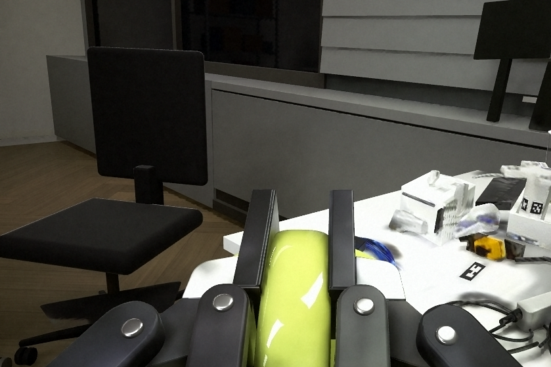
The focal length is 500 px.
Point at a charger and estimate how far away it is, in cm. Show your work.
Location: (536, 311)
Endpoints: (531, 297), (543, 324)
Size in the image = √((543 - 531)² + (324 - 297)²) = 30 px
True size ≈ 3.3 cm
Distance = focal length · true size / size in the image = 500 · 3.3 / 30 = 55.0 cm
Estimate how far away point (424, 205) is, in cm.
84.6
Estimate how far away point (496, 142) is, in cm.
173.1
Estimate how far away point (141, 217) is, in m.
1.592
